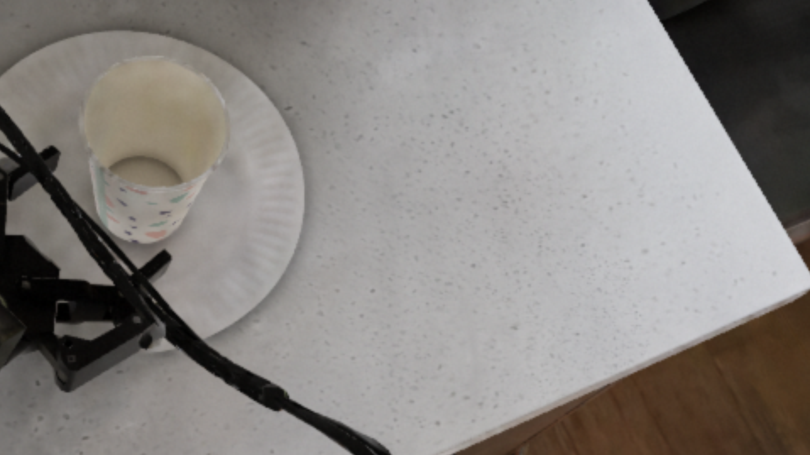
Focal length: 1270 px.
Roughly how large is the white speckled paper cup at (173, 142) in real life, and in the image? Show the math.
Actual size ≈ 8.4 cm
Opposite edges: (89, 161), (229, 130)
Size in the image = √((229 − 89)² + (161 − 130)²) = 143 px
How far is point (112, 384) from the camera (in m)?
0.799
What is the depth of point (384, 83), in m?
0.906
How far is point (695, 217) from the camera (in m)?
0.913
